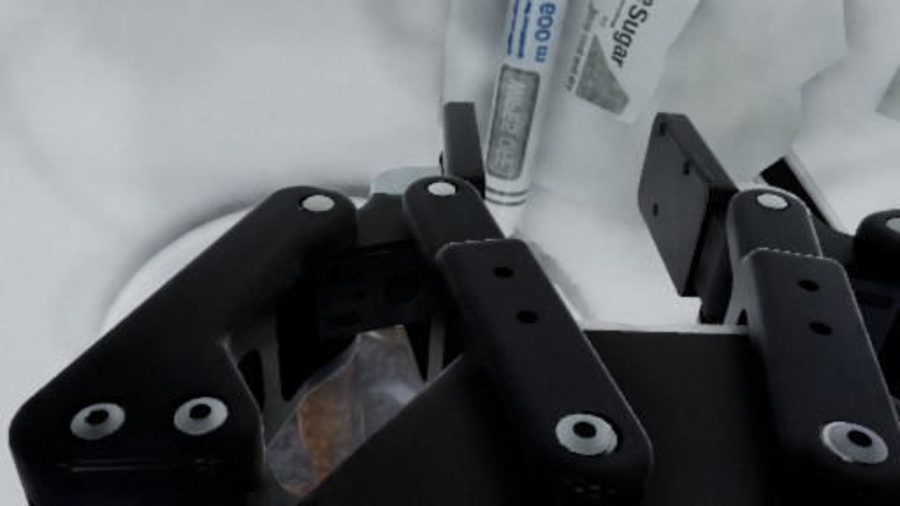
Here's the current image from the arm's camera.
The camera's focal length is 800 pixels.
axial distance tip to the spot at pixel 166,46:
7.7 centimeters.
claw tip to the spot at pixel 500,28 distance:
7.5 centimeters.
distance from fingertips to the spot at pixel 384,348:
11.0 centimeters.
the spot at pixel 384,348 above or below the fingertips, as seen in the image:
Below.
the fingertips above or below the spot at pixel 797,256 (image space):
Above.
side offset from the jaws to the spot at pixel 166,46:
10.4 centimeters left.
